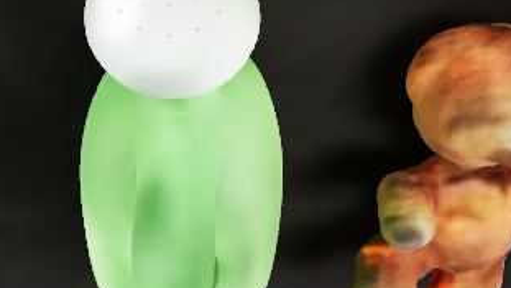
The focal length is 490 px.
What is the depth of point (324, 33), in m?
0.20
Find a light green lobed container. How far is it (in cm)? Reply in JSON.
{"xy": [173, 183], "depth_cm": 11.5}
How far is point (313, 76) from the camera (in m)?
0.20
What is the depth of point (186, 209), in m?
0.11
